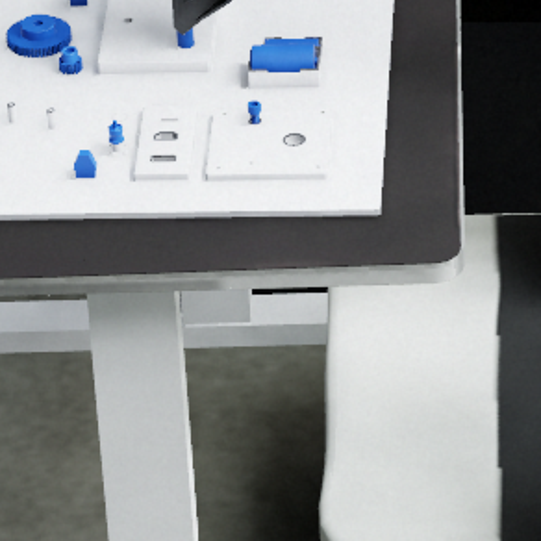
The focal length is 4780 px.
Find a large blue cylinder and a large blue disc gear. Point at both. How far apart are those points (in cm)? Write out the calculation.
Large blue cylinder: at (291, 63), depth ≈ 443.2 cm
Large blue disc gear: at (28, 30), depth ≈ 453.0 cm
Offset in the image plane ≈ 24.5 cm
Depth offset = 453.0 - 443.2 = 9.8 cm
Total distance = sqrt(offset in the image plane^2 + depth offset^2) = sqrt(24.5^2 + 9.8^2) = 26.4 cm
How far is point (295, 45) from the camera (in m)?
4.441
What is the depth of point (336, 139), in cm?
436.2
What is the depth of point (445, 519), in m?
4.815
